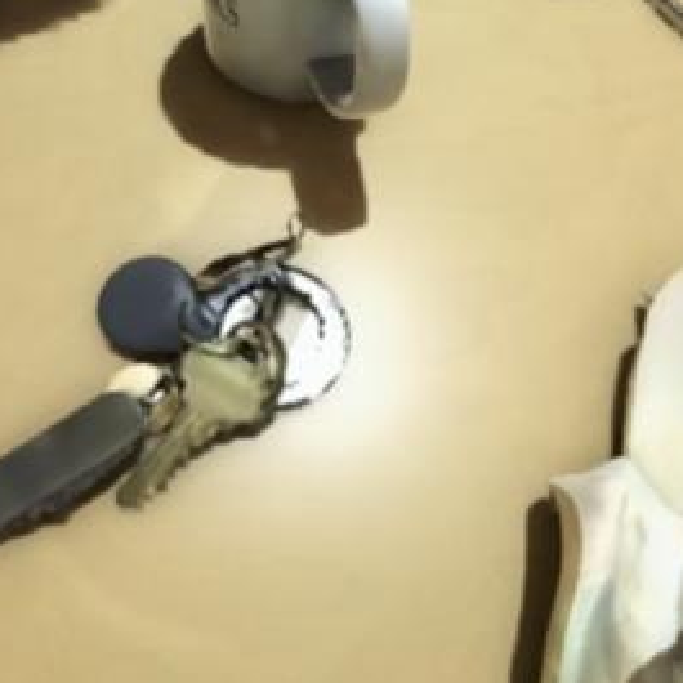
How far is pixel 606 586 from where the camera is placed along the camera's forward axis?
0.150 metres

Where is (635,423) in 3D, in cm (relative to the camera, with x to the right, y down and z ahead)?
(8.7, 2.6, 18.8)

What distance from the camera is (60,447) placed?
0.541ft

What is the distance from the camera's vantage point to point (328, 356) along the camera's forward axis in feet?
0.639

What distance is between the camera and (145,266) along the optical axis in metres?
0.191

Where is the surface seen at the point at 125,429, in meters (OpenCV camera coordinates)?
(-0.055, 0.024, 0.169)

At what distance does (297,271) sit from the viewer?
203 mm

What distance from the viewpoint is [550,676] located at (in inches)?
5.98

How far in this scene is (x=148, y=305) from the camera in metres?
0.186

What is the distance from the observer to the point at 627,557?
155 mm
